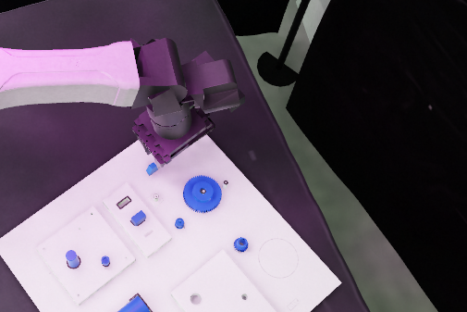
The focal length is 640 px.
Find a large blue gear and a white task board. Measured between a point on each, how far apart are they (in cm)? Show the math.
Large blue gear: at (199, 203), depth ≈ 102.2 cm
White task board: at (241, 306), depth ≈ 94.9 cm
Difference across the image ≈ 15.6 cm
Depth difference = 102.2 - 94.9 = 7.3 cm
Straight-line distance = sqrt(difference across the image^2 + depth difference^2) = sqrt(15.6^2 + 7.3^2) = 17.2 cm
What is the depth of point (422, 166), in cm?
147.7
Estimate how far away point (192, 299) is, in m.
0.965
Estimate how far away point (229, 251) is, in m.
0.999
